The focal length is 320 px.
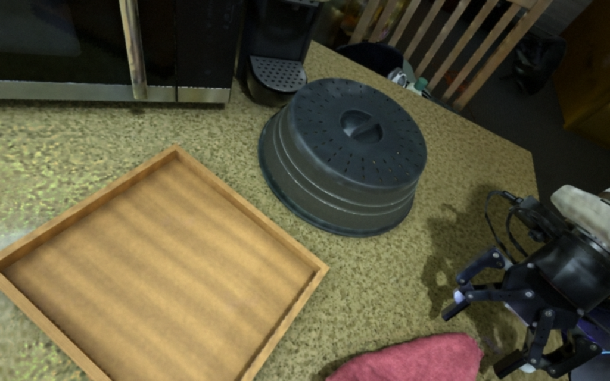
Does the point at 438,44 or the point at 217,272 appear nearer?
the point at 217,272

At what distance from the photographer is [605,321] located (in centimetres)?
67.7

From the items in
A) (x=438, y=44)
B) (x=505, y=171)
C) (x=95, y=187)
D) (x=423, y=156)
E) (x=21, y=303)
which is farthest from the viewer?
(x=438, y=44)

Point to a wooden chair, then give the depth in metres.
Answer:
[505,47], 0.963 metres

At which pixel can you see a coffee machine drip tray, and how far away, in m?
(270, 82), 0.488 m

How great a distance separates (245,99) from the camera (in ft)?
1.760

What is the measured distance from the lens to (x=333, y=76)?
0.651 meters

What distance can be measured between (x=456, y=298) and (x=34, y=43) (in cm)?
54.6

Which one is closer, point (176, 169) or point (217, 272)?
point (217, 272)

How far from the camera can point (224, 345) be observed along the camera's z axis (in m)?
0.320

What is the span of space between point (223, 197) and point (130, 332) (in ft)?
0.574

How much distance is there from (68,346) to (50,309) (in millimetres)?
47

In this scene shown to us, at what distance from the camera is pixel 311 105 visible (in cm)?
44.8

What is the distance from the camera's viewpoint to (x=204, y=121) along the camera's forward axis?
19.00 inches

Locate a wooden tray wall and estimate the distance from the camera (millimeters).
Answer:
(30, 244), 307 millimeters

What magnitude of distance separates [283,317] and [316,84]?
1.063ft

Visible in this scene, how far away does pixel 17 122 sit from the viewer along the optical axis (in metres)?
0.392

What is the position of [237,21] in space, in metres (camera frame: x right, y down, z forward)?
(-0.079, -0.201, 0.383)

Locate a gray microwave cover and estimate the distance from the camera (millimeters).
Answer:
(348, 115), 476 millimeters

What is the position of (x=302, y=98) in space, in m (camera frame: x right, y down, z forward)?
(-0.003, -0.128, 0.451)

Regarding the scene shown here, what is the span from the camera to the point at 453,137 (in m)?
0.659
